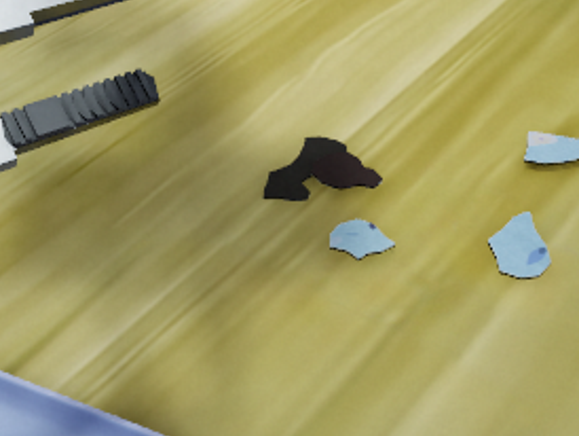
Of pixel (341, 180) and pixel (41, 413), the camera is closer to pixel (41, 413).
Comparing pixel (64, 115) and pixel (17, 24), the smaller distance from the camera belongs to pixel (17, 24).
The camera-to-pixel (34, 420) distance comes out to 416 millimeters.
